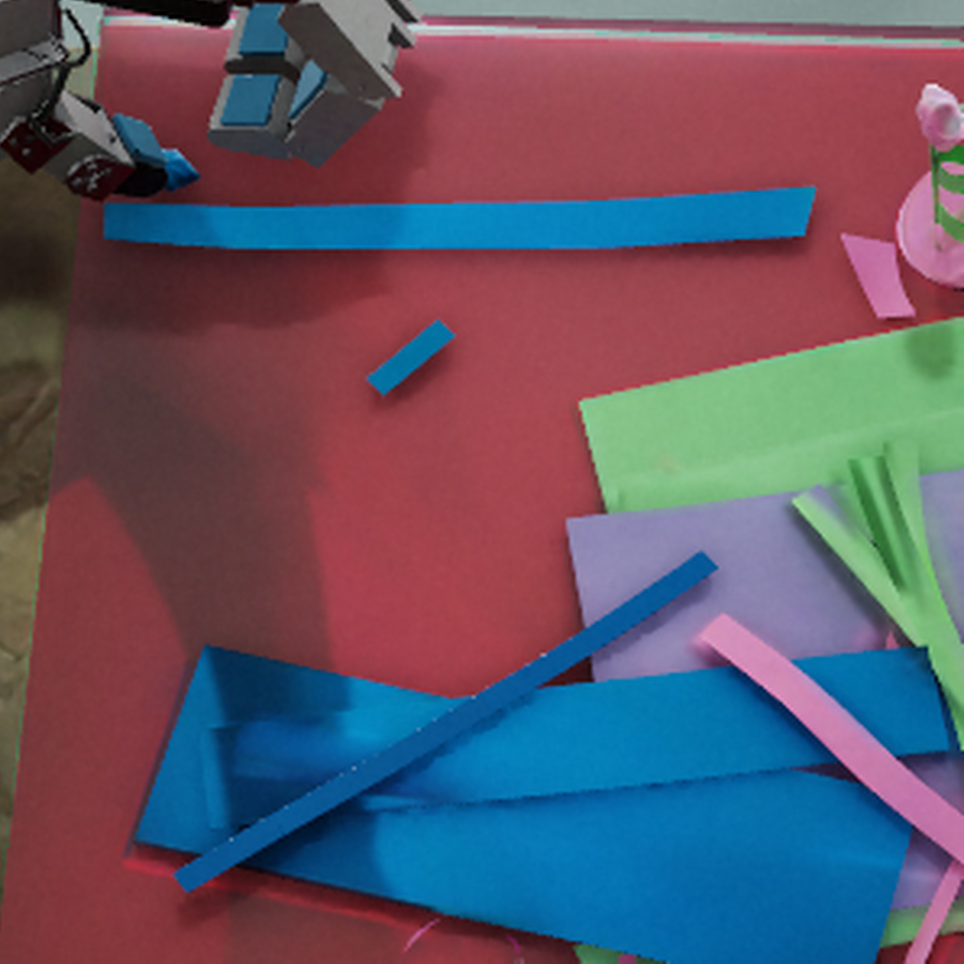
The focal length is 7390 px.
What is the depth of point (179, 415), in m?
2.70
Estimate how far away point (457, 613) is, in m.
2.64
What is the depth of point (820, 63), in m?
2.75
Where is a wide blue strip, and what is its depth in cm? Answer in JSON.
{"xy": [729, 723], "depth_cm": 259.0}
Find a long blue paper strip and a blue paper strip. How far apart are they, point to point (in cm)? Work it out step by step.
Long blue paper strip: at (347, 784), depth ≈ 259.2 cm
Blue paper strip: at (451, 224), depth ≈ 272.7 cm
Gap across the image ≈ 20.3 cm
Depth gap = 272.7 - 259.2 = 13.5 cm
Total distance = sqrt(gap across the image^2 + depth gap^2) = sqrt(20.3^2 + 13.5^2) = 24.4 cm
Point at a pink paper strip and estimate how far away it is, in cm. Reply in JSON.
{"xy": [777, 671], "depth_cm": 259.2}
